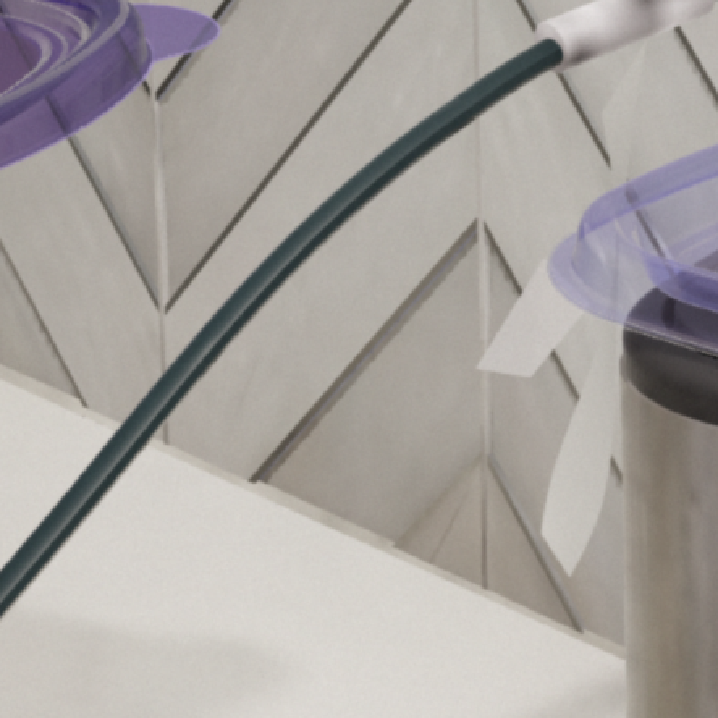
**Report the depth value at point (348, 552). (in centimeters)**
131 centimeters

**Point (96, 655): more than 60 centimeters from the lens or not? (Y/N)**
Y

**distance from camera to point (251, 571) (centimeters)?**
130 centimeters

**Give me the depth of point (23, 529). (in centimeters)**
134 centimeters

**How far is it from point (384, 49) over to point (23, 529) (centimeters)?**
18 centimeters

